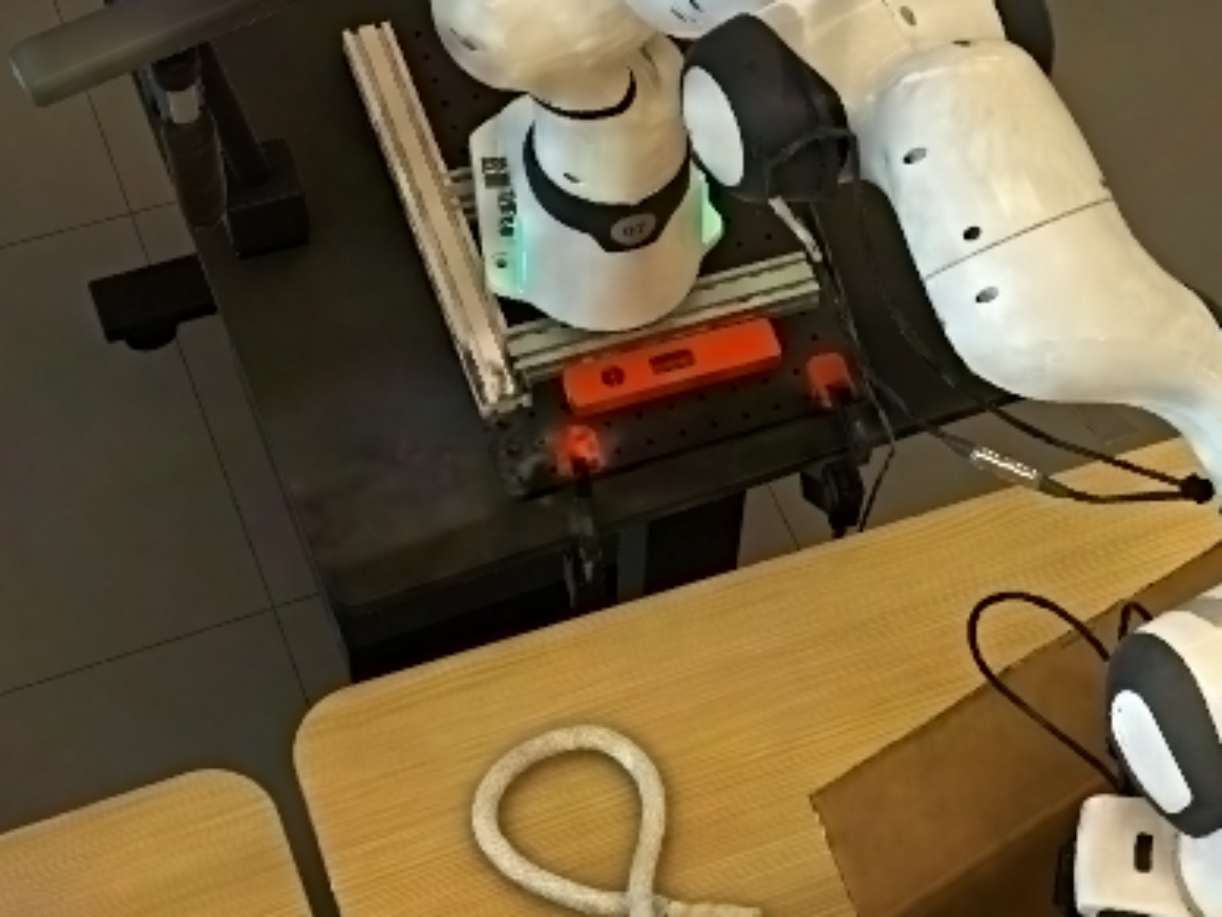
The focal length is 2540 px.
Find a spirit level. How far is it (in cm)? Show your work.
Location: (669, 367)
Edges: (567, 393), (777, 341)
Size in the image = √((777 − 567)² + (393 − 341)²) = 216 px
True size ≈ 16.7 cm
Depth = focal length × true size / size in the image = 2540 × 16.7 / 216 = 196.4 cm
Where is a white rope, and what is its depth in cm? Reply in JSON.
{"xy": [640, 767], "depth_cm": 179.7}
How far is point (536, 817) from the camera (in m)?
1.782
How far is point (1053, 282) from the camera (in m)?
1.293
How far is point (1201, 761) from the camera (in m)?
1.290
